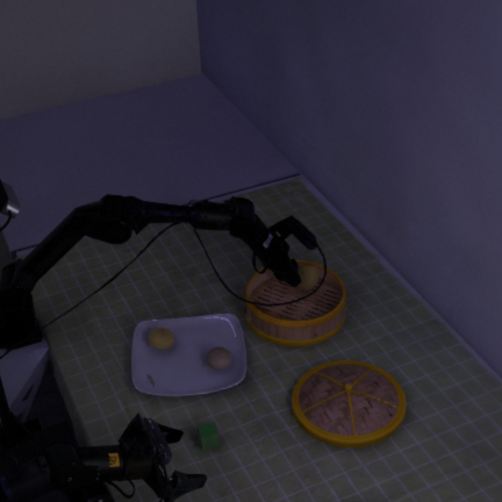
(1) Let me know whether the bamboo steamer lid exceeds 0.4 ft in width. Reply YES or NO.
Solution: YES.
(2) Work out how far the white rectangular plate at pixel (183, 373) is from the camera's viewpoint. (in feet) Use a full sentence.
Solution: Relative to the camera, the white rectangular plate at pixel (183, 373) sits at a depth of 6.1 ft.
